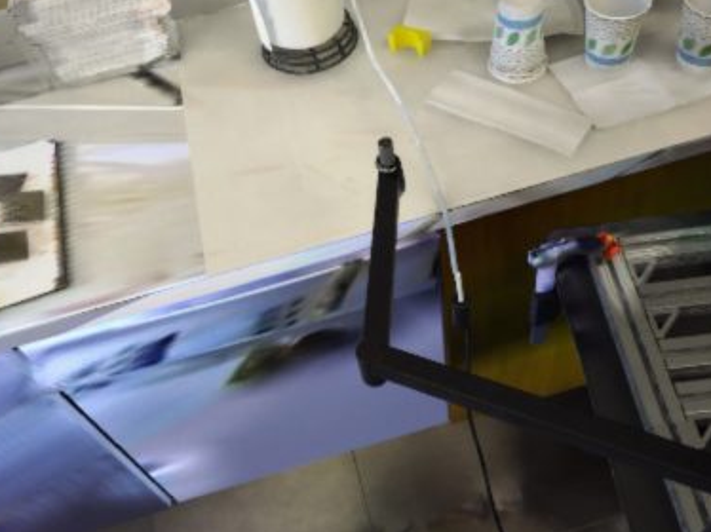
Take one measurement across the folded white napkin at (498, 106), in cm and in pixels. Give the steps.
Real size ≈ 23.4 cm
Edge pixels: (437, 85), (583, 137)
Apparent size = √((583 − 437)² + (137 − 85)²) = 155 px
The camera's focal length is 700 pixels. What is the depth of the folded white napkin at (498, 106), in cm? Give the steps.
Distance = focal length × real size ÷ apparent size = 700 × 23.4 ÷ 155 = 105.7 cm
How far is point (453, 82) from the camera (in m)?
1.09
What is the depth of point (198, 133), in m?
1.10
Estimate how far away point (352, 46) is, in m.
1.17
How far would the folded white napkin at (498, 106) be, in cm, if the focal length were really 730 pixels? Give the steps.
Distance = focal length × real size ÷ apparent size = 730 × 23.4 ÷ 155 = 110.2 cm
